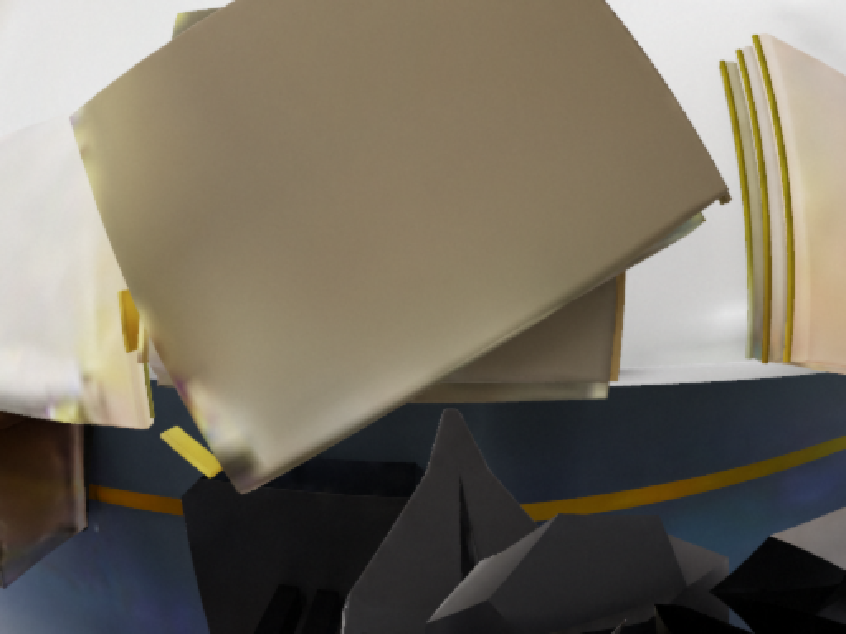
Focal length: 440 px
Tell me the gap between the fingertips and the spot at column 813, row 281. 415 mm
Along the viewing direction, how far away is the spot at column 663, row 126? 265 mm
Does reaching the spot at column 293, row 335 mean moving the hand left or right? Left
